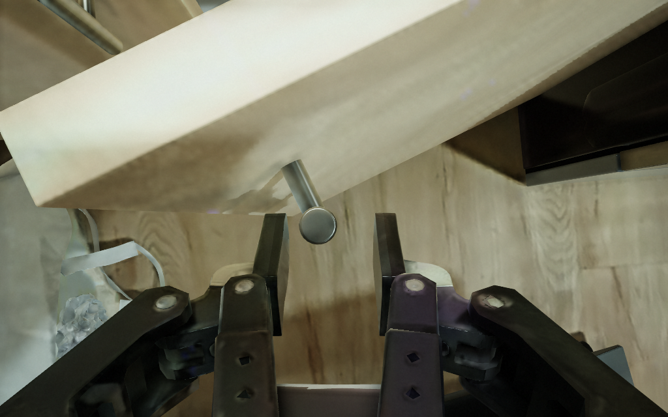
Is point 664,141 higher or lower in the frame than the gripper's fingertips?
Higher.
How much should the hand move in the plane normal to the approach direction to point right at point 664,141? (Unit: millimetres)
Right by 314mm, down by 84mm.
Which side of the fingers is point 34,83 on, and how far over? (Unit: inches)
Left by 11.1in.
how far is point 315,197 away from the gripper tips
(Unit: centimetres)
2.4cm.
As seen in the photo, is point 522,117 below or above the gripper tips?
Above.
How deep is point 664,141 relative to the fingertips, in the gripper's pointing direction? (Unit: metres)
0.311m.
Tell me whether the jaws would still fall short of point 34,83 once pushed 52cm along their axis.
No.
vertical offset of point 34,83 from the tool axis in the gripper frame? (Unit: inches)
Down by 1.4in.
